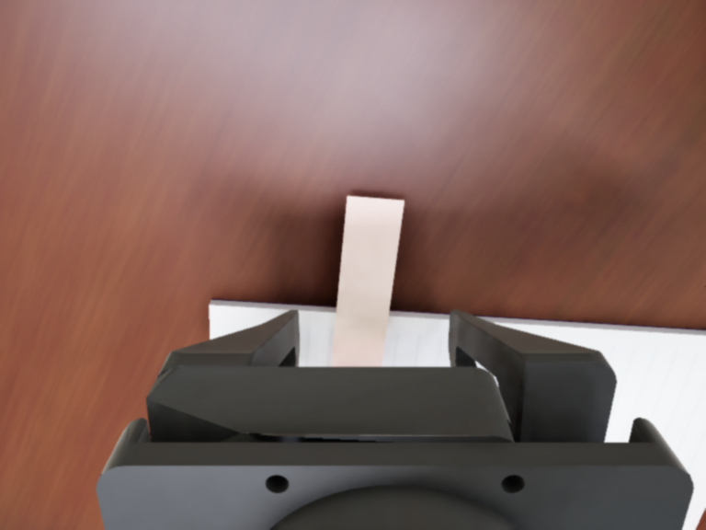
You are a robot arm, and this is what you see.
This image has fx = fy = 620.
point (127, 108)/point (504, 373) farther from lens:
Point (127, 108).
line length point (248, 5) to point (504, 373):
124 mm.
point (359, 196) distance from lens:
206 mm.
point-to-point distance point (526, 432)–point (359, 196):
98 mm.
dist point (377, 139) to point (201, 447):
120 mm.
